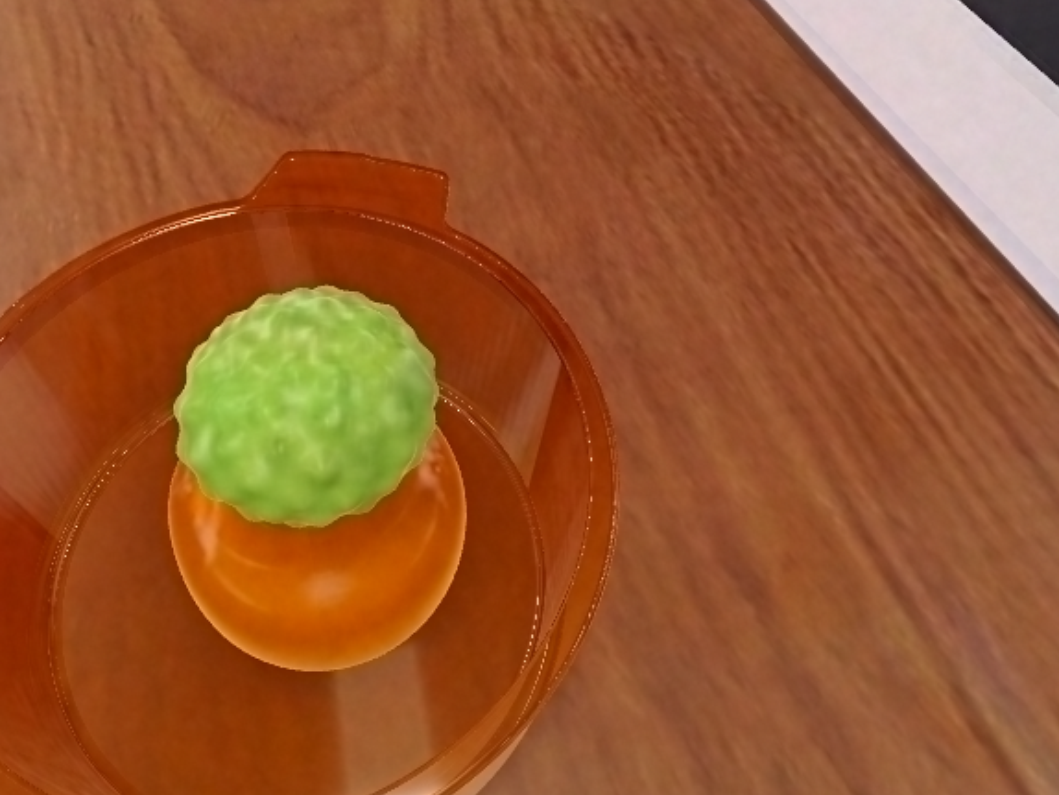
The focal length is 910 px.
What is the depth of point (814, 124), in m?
0.193
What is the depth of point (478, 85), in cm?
20.5
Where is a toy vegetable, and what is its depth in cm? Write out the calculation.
Location: (329, 537)
Endpoints: (271, 295), (349, 667)
Apparent size = sqrt((349 - 271)^2 + (667 - 295)^2) = 380 px
Physical size ≈ 4.9 cm
Depth = focal length * physical size / apparent size = 910 * 4.9 / 380 = 11.7 cm
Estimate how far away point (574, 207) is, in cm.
18.1
